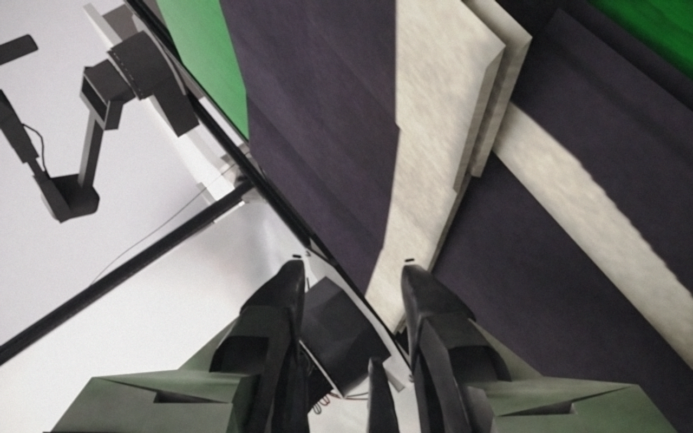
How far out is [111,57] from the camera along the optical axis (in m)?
0.824

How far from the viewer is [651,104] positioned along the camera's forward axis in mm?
89

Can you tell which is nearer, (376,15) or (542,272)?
(376,15)

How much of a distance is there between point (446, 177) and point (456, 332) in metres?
0.056

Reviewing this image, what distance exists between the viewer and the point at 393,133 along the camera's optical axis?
0.572 feet

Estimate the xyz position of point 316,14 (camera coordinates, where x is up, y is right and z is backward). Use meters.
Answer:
(0.063, -0.009, -0.165)

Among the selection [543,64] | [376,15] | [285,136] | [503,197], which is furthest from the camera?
[285,136]

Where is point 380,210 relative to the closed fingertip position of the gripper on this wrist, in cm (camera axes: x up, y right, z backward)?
(2.2, 1.4, -8.0)

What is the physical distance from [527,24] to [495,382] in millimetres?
70

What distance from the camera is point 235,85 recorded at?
360 millimetres

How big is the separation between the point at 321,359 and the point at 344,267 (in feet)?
0.923

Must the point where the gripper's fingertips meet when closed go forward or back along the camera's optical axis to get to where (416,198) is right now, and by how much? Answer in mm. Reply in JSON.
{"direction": "forward", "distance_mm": 38}

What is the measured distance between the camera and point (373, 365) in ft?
0.774

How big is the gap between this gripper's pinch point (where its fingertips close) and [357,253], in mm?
139

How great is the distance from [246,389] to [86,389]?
0.024 m

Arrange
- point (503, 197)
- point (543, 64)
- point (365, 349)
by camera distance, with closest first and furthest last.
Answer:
point (543, 64), point (503, 197), point (365, 349)

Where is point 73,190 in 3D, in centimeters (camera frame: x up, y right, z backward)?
(4.7, -49.9, -96.1)

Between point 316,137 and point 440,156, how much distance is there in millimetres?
113

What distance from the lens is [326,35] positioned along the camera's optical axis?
16.9 cm

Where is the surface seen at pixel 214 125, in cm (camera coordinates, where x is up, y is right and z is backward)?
(16.5, -23.8, -94.7)

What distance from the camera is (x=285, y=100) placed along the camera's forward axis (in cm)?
25.4

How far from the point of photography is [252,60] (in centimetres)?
26.0

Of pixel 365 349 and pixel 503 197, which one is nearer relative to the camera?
pixel 503 197

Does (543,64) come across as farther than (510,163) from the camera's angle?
No

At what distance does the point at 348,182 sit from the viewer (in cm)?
25.0

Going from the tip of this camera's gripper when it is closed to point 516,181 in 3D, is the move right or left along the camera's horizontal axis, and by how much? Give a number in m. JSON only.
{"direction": "right", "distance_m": 0.044}

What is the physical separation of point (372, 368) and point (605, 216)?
0.146m
